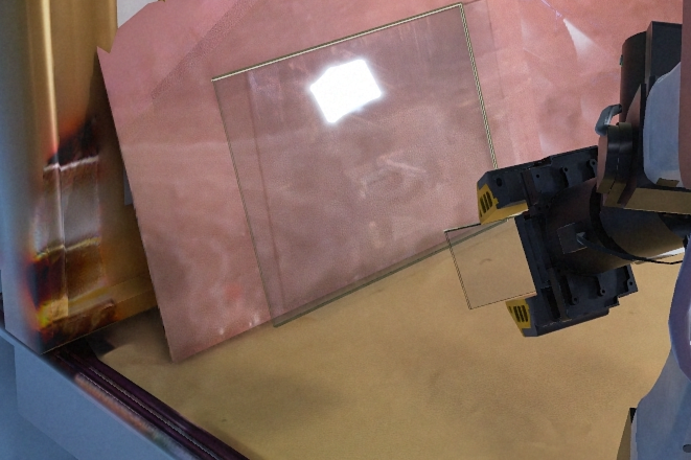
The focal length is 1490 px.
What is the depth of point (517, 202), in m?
0.952
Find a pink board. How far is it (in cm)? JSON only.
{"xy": [163, 171], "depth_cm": 101.0}
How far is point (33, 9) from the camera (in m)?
0.908
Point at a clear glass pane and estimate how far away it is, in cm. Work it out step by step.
Position in the image: (412, 120)
Opposite edges: (330, 41), (400, 270)
Size in pixels = sqrt((400 - 330)^2 + (270 - 41)^2) = 239 px
Actual size ≈ 18.6 cm
Depth = focal length * actual size / size in pixels = 1490 * 18.6 / 239 = 116.0 cm
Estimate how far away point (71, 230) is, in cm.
100.4
